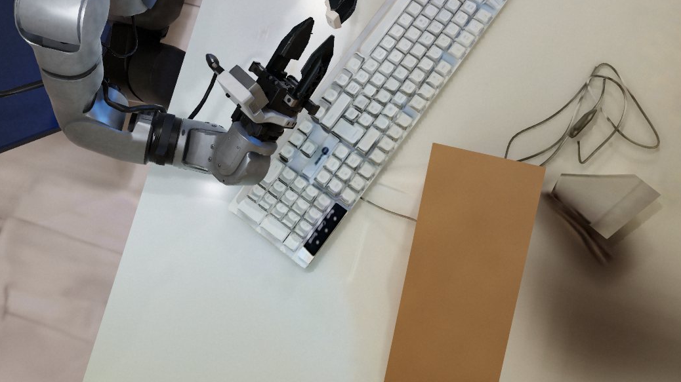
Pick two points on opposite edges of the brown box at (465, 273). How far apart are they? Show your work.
Physical size ≈ 11.9 cm
Edges: (408, 262), (520, 285)
Apparent size = √((520 − 408)² + (285 − 262)²) = 114 px
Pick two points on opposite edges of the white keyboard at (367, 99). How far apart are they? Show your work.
Physical size ≈ 13.0 cm
Edges: (330, 71), (409, 130)
Apparent size = √((409 − 330)² + (130 − 71)²) = 99 px
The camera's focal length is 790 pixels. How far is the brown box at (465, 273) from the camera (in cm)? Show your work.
Distance = focal length × physical size ÷ apparent size = 790 × 11.9 ÷ 114 = 82.5 cm
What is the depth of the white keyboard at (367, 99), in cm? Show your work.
Distance = focal length × physical size ÷ apparent size = 790 × 13.0 ÷ 99 = 103.7 cm
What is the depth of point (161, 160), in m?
0.934
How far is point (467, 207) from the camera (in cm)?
85.2
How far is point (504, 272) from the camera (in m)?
0.837
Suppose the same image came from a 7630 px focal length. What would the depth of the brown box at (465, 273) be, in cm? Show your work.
Distance = focal length × physical size ÷ apparent size = 7630 × 11.9 ÷ 114 = 796.5 cm
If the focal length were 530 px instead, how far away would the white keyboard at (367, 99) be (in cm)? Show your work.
Distance = focal length × physical size ÷ apparent size = 530 × 13.0 ÷ 99 = 69.6 cm
